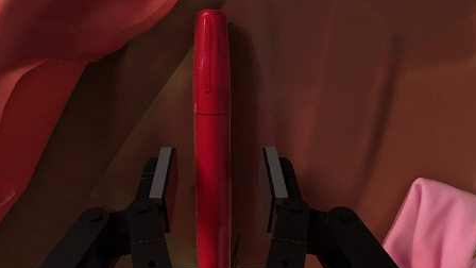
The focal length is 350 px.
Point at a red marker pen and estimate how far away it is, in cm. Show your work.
Position in the image: (208, 188)
Edge pixels: (195, 194), (230, 194)
Apparent size = 230 − 195 = 35 px
True size ≈ 1.8 cm
Distance = focal length × true size ÷ apparent size = 350 × 1.8 ÷ 35 = 18.0 cm
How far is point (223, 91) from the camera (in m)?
0.17
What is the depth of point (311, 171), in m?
0.19
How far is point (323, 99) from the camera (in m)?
0.18
